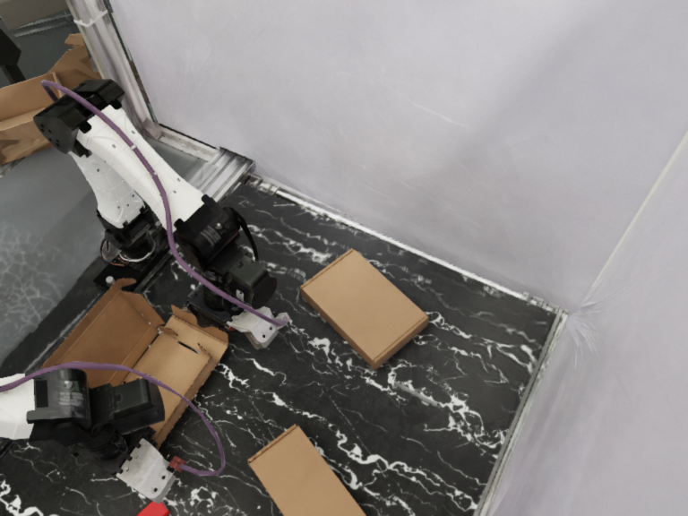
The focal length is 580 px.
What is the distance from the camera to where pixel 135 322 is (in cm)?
97.9

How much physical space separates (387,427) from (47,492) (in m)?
0.549

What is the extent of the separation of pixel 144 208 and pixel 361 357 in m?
0.468

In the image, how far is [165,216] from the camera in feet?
2.603

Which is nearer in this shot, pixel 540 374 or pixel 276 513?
pixel 276 513

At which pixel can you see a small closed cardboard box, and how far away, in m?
(283,478), 0.861 m

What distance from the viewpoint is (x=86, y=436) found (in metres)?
0.713

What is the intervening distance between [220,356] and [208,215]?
310mm

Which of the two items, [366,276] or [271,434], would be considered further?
[366,276]

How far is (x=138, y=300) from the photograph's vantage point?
93.6cm

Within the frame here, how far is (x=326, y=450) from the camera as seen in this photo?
0.934 m

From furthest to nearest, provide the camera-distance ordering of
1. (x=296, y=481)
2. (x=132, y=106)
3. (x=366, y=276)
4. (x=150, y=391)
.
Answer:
(x=132, y=106) > (x=366, y=276) > (x=296, y=481) > (x=150, y=391)

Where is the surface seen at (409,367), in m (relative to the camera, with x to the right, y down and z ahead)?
(0.115, 0.192, 1.009)

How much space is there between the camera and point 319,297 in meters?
1.055

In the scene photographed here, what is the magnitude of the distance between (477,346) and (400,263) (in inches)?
8.64

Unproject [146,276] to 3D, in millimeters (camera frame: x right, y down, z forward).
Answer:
(-391, 36, 1140)

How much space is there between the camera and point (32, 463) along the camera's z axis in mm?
938

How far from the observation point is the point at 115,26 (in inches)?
75.46
